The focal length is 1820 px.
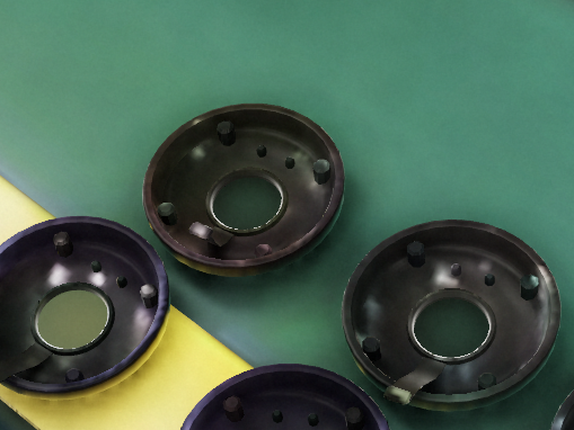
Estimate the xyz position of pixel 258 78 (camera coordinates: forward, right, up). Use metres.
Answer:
(0.415, -0.006, 0.031)

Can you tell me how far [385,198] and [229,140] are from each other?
0.04m

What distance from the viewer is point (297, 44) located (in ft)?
1.38

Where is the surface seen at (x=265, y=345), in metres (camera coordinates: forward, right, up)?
(0.374, -0.004, -0.027)

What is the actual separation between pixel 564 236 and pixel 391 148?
1.72 inches

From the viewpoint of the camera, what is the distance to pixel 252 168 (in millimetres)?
396

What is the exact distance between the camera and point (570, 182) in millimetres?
389

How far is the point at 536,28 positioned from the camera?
414 millimetres

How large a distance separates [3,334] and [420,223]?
0.09 m

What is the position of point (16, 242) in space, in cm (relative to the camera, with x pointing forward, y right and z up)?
(38.4, -5.7, -0.6)

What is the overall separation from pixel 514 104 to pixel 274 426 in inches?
3.73

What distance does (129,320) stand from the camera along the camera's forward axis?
1.237ft

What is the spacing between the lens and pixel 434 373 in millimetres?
361

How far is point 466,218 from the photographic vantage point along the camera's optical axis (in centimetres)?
38.6

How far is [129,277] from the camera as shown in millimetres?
383

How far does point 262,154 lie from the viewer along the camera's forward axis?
1.305ft
